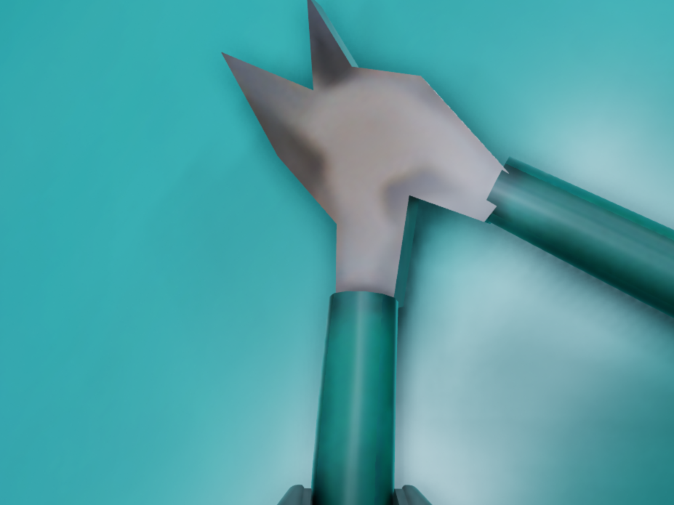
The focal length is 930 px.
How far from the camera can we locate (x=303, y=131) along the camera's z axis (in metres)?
0.137

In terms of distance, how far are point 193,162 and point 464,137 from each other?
2.10 inches

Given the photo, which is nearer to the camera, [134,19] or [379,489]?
[379,489]

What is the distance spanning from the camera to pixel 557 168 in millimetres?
151

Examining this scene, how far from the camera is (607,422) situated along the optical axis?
0.467 ft

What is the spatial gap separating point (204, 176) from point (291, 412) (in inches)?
1.71

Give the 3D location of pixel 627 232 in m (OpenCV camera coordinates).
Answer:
(0.039, -0.003, 0.126)

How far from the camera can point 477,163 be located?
130 mm

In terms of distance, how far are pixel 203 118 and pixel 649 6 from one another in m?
0.077

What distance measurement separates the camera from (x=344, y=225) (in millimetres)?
133

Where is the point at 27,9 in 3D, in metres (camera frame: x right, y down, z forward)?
(-0.058, -0.045, 0.173)

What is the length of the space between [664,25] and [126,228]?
0.097 m

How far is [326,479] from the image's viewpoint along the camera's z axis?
12.1 cm

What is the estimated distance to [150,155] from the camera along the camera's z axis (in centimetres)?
16.3

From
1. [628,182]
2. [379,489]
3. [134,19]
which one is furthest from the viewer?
[134,19]

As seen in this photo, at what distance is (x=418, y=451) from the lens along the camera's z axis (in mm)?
147

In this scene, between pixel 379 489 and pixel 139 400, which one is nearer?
pixel 379 489

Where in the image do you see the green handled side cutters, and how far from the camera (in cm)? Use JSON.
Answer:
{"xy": [341, 153], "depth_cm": 13.5}
